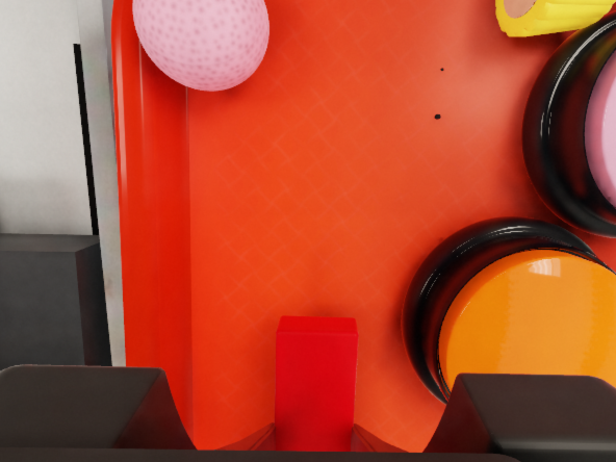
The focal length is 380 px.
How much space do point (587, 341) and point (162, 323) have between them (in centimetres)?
15.1

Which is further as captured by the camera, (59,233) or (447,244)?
(59,233)

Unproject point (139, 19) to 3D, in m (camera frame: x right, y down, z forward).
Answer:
(-0.047, -0.059, 0.110)

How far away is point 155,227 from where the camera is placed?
0.144 m

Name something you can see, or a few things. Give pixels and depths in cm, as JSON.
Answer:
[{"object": "red rectangular block", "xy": [303, 414], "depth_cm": 13.7}]

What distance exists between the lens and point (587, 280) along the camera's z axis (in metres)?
0.119

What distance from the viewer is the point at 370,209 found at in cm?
15.2

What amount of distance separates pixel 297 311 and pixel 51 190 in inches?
4.82

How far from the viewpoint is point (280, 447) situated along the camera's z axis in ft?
0.460

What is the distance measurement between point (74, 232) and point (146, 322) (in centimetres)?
6.6

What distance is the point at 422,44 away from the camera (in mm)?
140

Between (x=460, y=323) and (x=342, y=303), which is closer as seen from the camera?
(x=460, y=323)

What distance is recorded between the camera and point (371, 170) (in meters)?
0.149

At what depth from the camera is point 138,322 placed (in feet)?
0.487

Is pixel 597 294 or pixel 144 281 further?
pixel 144 281

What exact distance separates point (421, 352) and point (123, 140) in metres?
0.135

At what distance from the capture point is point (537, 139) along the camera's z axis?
5.30 inches

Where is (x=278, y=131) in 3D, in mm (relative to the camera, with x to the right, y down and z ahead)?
(-11, -38, 147)
